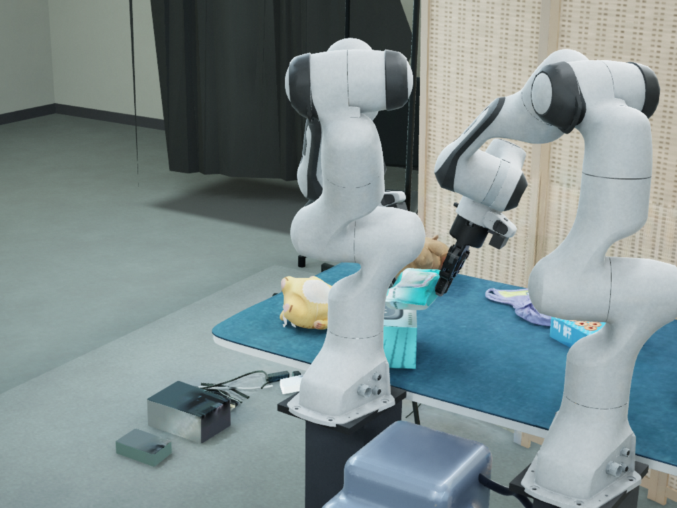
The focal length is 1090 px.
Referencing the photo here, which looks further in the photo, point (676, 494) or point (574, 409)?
point (676, 494)

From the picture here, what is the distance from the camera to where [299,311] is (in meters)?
2.477

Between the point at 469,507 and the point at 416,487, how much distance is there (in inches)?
4.76

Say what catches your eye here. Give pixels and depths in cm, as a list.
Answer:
- yellow plush toy (309,308): 248.2 cm
- grey box (131,446): 347.0 cm
- dark-topped grey case (181,401): 365.7 cm

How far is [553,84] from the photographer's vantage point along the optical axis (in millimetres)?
1752

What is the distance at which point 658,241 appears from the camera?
3.115 m

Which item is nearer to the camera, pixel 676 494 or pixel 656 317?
pixel 656 317

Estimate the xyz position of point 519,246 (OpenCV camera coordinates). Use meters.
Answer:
(0.573, -0.024, 3.457)

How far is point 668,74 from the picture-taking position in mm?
2992

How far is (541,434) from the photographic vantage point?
2.091 metres

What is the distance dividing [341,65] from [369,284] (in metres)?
0.438

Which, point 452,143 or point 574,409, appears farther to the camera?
point 452,143

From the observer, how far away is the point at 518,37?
129.73 inches

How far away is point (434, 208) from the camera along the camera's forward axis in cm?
370.1

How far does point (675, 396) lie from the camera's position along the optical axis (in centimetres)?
221.1

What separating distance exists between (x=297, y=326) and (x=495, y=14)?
52.71 inches

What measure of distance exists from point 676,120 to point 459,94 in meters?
0.756

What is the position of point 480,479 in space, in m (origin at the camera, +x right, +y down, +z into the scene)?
(0.249, 0.394, 1.902)
